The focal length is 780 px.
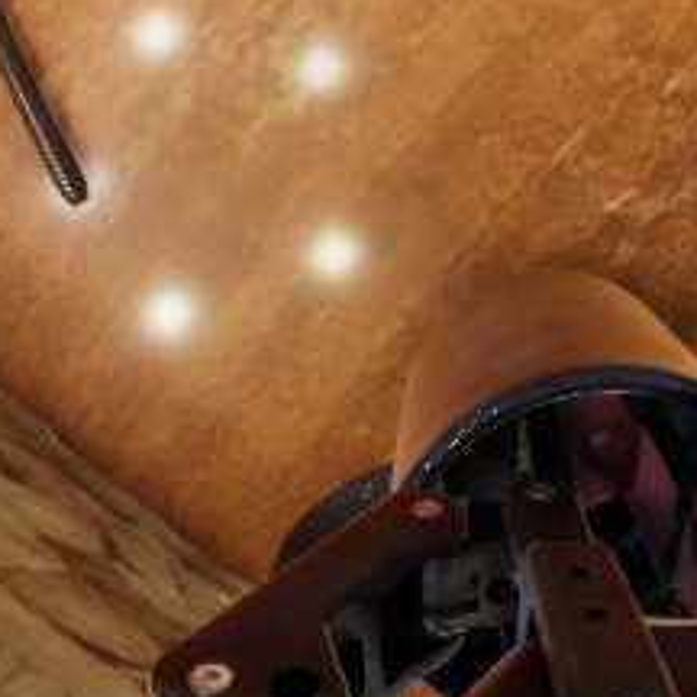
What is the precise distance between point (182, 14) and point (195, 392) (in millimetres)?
110

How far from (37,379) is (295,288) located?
0.298 feet

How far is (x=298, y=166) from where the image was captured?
0.21 metres

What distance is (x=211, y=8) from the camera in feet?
0.67

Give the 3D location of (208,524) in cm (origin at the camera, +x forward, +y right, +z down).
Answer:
(24.8, -4.7, 5.6)

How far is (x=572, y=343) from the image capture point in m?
0.14

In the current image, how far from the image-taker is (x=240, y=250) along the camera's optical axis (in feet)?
0.73

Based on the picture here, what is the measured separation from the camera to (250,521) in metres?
0.25

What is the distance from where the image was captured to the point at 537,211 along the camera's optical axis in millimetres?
209

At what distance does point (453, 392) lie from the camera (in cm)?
14.5

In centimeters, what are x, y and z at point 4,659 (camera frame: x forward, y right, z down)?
(16.0, -8.2, 6.8)

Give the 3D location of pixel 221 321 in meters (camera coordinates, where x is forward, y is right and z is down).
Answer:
(0.228, -0.037, -0.008)

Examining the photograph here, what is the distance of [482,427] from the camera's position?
12.6cm

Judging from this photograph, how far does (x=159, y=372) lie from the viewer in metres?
0.23

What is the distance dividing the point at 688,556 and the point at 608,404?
0.137ft
